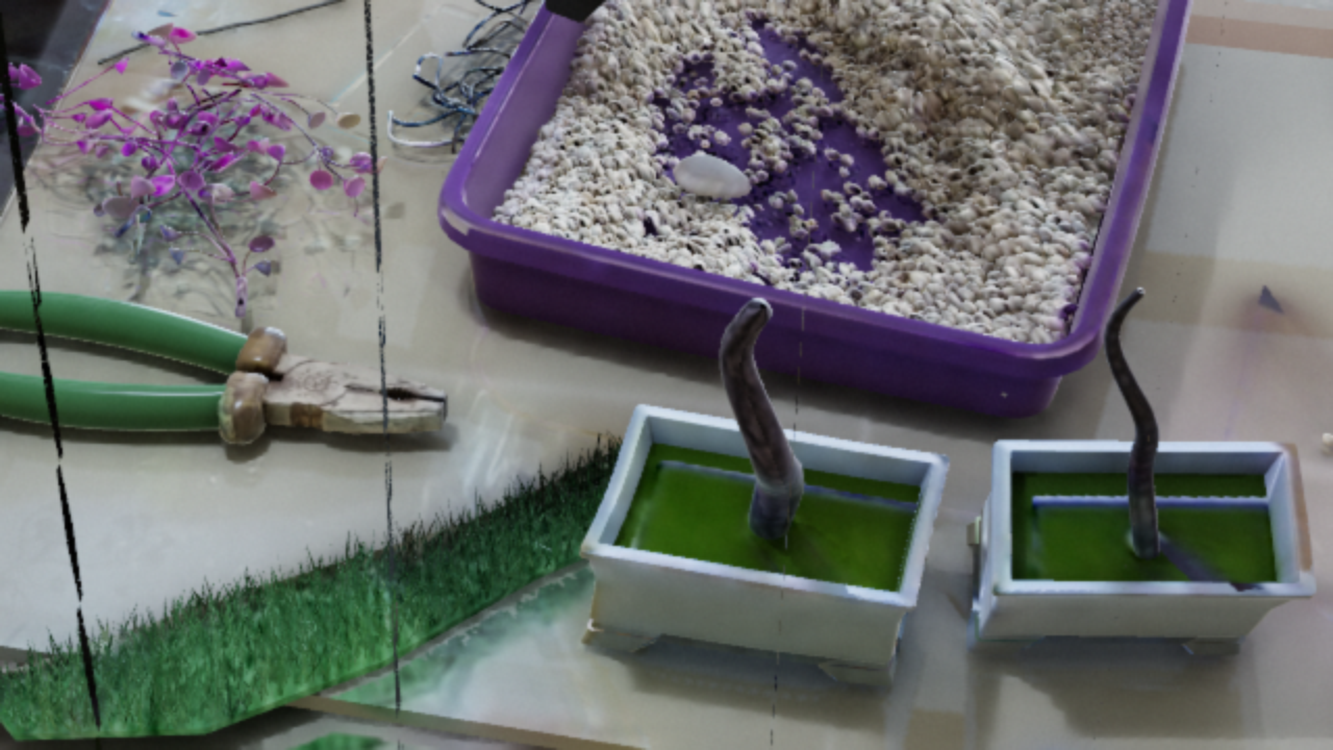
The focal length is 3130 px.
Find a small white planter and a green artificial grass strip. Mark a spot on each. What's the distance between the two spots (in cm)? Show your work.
Small white planter: pixel (1209, 534), depth ≈ 102.7 cm
Green artificial grass strip: pixel (242, 646), depth ≈ 102.7 cm
Offset in the image plane ≈ 32.0 cm
Depth offset = 102.7 − 102.7 = 0.0 cm
Total distance = √(offset in the image plane² + depth offset²) = √(32.0² + 0.0²) = 32.0 cm
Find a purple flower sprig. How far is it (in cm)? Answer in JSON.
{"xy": [259, 190], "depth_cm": 117.3}
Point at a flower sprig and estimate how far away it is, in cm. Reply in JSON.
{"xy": [253, 82], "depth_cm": 121.4}
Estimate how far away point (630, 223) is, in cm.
117.4
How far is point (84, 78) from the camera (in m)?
1.26
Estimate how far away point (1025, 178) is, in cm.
120.4
